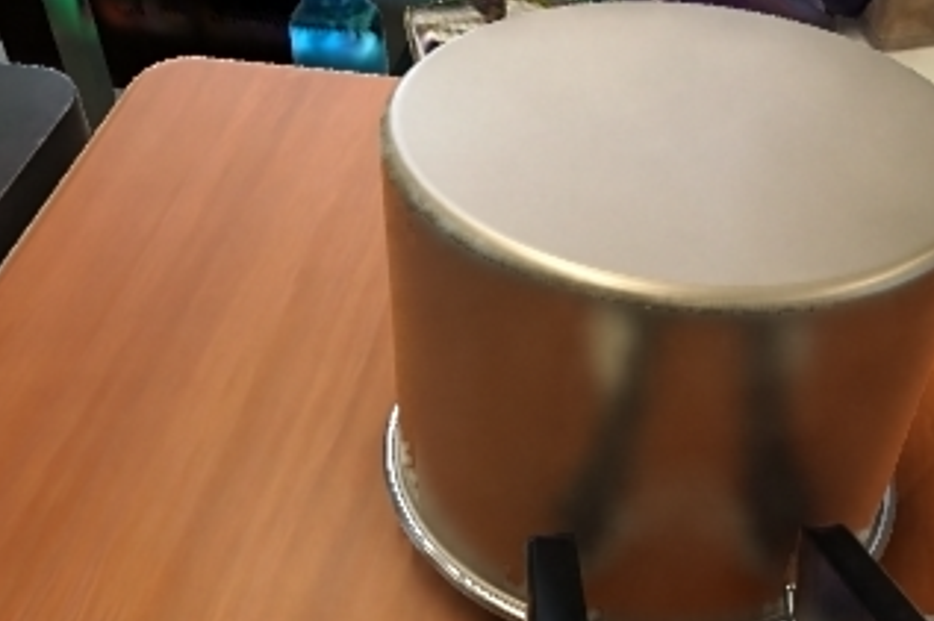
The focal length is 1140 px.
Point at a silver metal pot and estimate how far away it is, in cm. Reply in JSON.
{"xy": [626, 198], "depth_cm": 15.1}
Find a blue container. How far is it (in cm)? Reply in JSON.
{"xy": [334, 27], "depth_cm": 142.6}
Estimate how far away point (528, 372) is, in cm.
15.2
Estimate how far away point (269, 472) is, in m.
0.219
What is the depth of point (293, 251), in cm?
26.2
